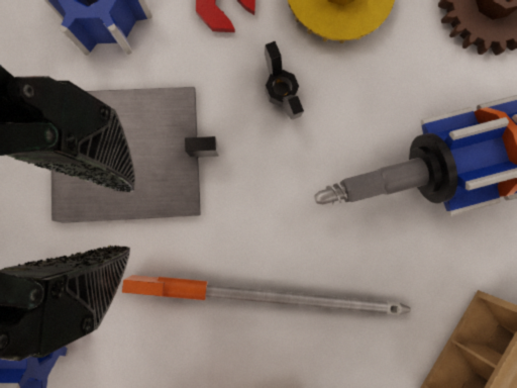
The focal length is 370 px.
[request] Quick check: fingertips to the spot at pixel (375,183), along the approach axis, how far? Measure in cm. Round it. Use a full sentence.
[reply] The axial distance from the jaws to the spot at pixel (375,183) is 6 cm.
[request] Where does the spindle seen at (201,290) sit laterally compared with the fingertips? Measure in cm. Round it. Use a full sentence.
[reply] To line the gripper up with the spindle seen at (201,290), it needs to move 3 cm to the right.
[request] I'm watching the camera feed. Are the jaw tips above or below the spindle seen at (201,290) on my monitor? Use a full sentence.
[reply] The jaw tips appear above the spindle seen at (201,290) in the 2D image.
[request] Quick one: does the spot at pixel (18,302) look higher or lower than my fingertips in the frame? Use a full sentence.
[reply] The spot at pixel (18,302) is lower in the frame.
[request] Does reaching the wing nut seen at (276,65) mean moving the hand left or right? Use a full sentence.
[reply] To bring the tool in line with the wing nut seen at (276,65), nudge it right.
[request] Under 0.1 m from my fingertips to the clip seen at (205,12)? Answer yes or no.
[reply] No
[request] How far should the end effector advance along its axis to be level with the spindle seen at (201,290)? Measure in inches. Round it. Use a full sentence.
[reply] To be level with the spindle seen at (201,290), the gripper must still advance 3 in.
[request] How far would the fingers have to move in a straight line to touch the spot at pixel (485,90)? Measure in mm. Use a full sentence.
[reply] The distance separating the spot at pixel (485,90) from the fingertips is 294 mm.
